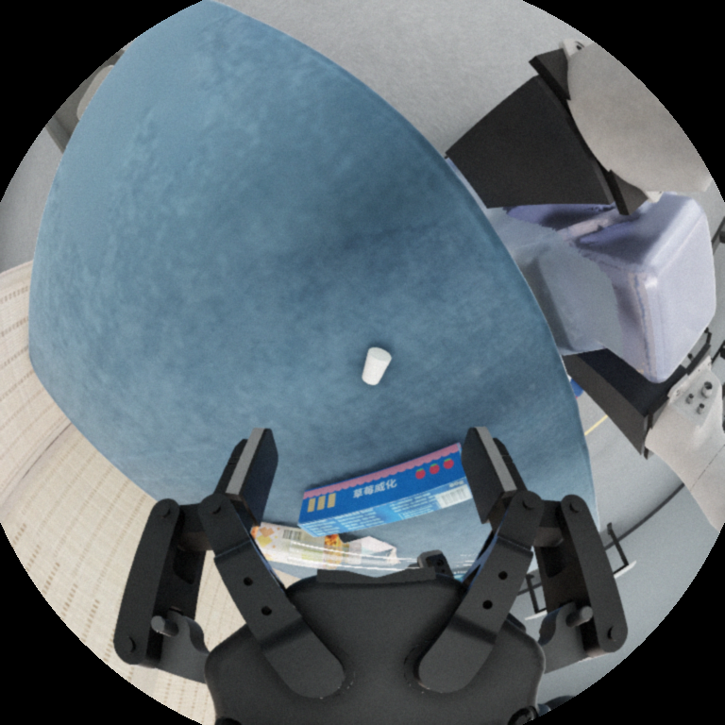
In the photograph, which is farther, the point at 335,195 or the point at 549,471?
the point at 549,471

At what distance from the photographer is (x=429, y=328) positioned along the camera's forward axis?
0.22 m

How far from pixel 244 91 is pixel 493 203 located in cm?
44.3

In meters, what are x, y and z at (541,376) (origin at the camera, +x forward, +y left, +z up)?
(0.241, -0.185, -0.014)

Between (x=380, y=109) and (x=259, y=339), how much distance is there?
0.715ft

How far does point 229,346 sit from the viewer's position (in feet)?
0.78

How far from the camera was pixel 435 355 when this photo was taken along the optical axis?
234mm

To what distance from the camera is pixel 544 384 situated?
0.24 metres

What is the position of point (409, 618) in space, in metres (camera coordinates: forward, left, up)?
(0.043, -0.011, -0.060)

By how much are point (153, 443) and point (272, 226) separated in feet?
1.18

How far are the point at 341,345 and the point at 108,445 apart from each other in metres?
0.51

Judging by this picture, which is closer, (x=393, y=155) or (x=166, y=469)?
(x=393, y=155)

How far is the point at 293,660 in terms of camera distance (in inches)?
1.14

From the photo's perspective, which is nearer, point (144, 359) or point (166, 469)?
point (144, 359)

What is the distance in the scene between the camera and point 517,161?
0.24 metres

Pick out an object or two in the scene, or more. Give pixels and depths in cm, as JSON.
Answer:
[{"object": "white stopper", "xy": [375, 374], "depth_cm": 22.4}, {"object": "clear glass tube", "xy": [363, 565], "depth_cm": 16.9}, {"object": "blue long box", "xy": [359, 506], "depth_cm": 27.2}]

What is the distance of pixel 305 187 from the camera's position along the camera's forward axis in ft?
0.56

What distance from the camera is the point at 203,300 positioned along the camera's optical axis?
215mm
